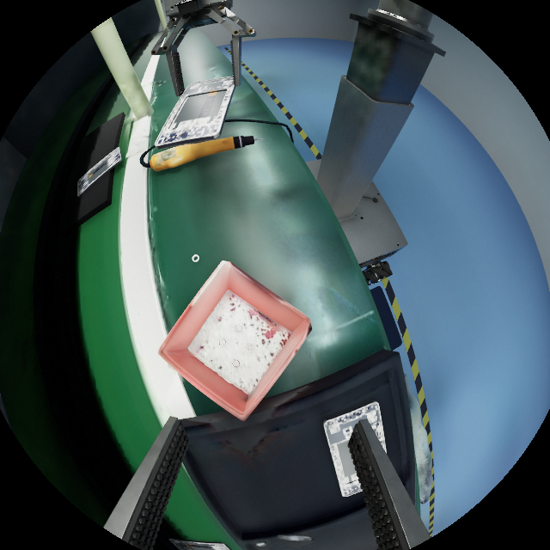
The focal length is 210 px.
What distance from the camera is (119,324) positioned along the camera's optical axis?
31.5 centimetres

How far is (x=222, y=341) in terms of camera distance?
10.57 inches

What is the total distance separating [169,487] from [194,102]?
1.199 ft

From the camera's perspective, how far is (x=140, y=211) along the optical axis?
12.59 inches

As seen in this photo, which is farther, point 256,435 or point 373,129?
point 373,129

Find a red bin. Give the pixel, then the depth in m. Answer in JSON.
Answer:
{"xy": [191, 372], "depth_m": 0.209}

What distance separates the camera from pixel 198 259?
0.991 feet

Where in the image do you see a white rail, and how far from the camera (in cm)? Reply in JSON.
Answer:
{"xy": [134, 258], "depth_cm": 29.8}

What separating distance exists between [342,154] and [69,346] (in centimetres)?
84.7

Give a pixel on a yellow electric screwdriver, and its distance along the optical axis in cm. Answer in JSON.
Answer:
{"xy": [196, 151], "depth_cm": 32.8}

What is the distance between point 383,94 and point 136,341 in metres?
0.64

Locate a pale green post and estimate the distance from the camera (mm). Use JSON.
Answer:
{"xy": [135, 87], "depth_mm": 304}

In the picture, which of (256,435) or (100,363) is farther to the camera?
(100,363)

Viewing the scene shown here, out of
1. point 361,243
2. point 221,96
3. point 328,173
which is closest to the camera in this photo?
point 221,96

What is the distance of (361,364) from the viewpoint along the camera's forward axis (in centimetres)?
24.6

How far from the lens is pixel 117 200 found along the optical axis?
38.2cm

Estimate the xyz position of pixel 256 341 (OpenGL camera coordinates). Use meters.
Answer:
(-0.024, -0.088, -0.269)

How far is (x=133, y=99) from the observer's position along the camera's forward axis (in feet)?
1.09

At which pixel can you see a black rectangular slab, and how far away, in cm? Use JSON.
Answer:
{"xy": [83, 210], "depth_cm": 35.7}

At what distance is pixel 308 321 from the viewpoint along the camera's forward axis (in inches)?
9.02

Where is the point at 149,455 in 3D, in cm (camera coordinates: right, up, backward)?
(-5.4, -7.8, -5.5)

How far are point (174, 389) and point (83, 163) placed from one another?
0.71m
